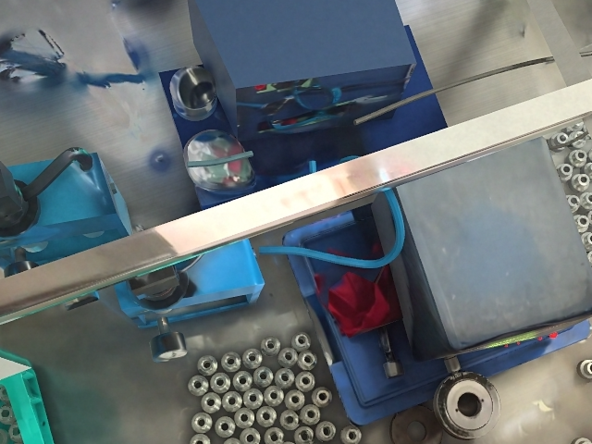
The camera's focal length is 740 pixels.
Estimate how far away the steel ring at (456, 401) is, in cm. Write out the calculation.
True span ≈ 9.1 cm
Edges: (432, 405), (500, 405)
Span in the image = 500 - 432 = 68 px
Depth = focal length × true span / span in the image = 740 × 9.1 / 68 = 99.0 cm
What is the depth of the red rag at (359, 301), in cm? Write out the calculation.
True span ≈ 9.8 cm
Edges: (330, 309), (396, 292)
Span in the image = √((396 - 330)² + (309 - 292)²) = 68 px
Depth = focal length × true span / span in the image = 740 × 9.8 / 68 = 106.6 cm
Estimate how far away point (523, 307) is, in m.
0.91
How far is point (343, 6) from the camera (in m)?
1.00
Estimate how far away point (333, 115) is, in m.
1.10
